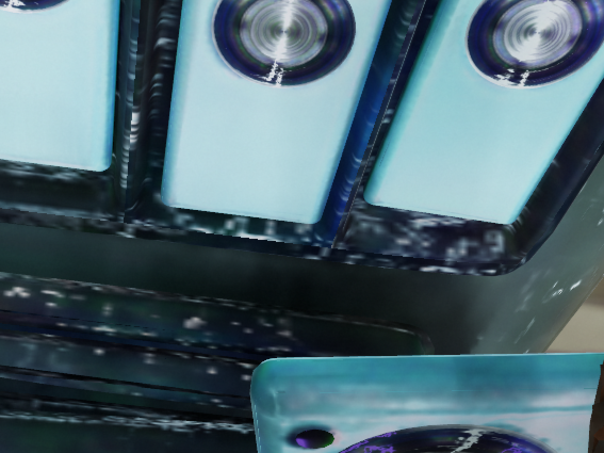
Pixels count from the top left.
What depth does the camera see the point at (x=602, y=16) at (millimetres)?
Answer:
223 mm.
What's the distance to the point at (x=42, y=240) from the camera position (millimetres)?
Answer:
309 mm.
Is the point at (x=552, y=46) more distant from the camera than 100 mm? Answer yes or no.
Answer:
Yes.
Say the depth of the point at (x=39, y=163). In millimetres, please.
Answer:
262 mm.
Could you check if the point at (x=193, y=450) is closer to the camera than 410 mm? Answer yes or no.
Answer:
Yes.
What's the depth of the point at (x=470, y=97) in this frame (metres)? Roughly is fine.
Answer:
0.24 m.
